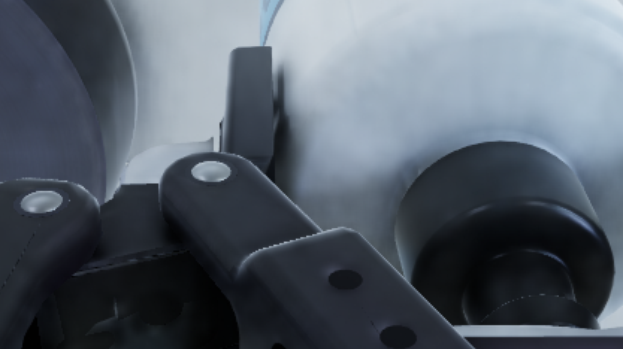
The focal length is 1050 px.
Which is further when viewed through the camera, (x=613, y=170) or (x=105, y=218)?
(x=613, y=170)

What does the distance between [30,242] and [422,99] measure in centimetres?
5.7

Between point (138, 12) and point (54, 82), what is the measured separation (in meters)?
0.063

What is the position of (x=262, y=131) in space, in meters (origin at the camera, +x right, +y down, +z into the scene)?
(-0.006, -0.005, 0.133)

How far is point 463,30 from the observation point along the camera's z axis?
0.136m

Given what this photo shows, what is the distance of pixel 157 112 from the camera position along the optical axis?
0.357 meters

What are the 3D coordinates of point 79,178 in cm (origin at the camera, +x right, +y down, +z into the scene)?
(-6.6, 0.1, 30.0)

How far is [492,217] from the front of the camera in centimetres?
12.6

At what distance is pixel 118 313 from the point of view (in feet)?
0.382

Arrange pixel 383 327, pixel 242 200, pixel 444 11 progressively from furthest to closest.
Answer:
pixel 444 11, pixel 242 200, pixel 383 327

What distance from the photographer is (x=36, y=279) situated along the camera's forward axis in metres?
0.103

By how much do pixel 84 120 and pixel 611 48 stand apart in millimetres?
183

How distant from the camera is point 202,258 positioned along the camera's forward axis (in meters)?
0.109

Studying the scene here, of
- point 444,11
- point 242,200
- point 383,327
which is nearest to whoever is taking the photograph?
point 383,327

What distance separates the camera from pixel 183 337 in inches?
4.78

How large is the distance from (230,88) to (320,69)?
0.043 feet

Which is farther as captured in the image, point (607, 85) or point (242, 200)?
point (607, 85)

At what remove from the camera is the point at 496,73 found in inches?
5.42

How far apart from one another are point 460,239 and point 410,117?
20mm

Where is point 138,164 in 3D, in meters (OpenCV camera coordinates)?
(-0.022, -0.001, 0.131)

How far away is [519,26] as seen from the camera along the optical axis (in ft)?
0.445

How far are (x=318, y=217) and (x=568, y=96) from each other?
3.7cm

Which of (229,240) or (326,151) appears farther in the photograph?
(326,151)
